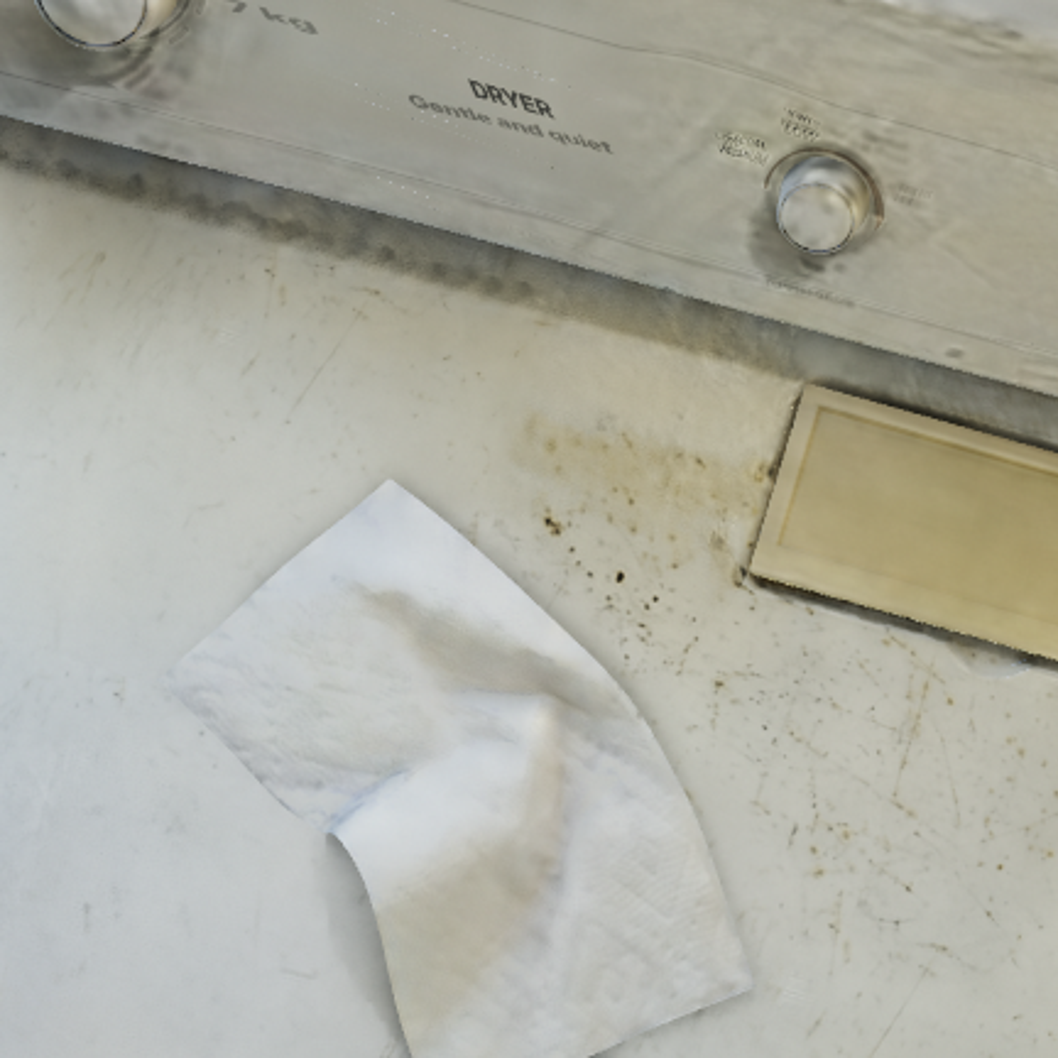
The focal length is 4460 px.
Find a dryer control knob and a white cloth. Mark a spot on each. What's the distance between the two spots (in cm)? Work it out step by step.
Dryer control knob: pixel (809, 199), depth ≈ 186.6 cm
White cloth: pixel (557, 939), depth ≈ 193.0 cm
Offset in the image plane ≈ 33.5 cm
Depth offset = 193.0 - 186.6 = 6.4 cm
Straight-line distance = √(offset in the image plane² + depth offset²) = √(33.5² + 6.4²) = 34.1 cm
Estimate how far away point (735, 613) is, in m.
1.958
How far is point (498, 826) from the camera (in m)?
1.921
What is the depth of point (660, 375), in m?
1.977
